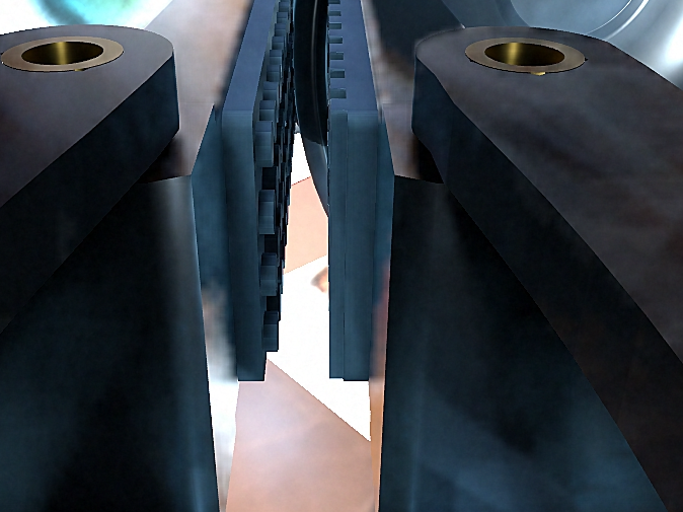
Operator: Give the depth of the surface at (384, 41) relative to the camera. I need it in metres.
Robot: Somewhere near 0.064 metres.
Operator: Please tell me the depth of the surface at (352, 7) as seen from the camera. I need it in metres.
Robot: Maybe 0.077 metres.
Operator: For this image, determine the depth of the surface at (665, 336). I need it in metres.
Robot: Estimated at 0.022 metres.
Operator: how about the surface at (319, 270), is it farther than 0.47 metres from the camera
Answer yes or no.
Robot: No.
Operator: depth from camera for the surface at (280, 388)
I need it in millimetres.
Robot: It's roughly 282 millimetres from the lens.
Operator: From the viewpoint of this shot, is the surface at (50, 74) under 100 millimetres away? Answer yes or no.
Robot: Yes.
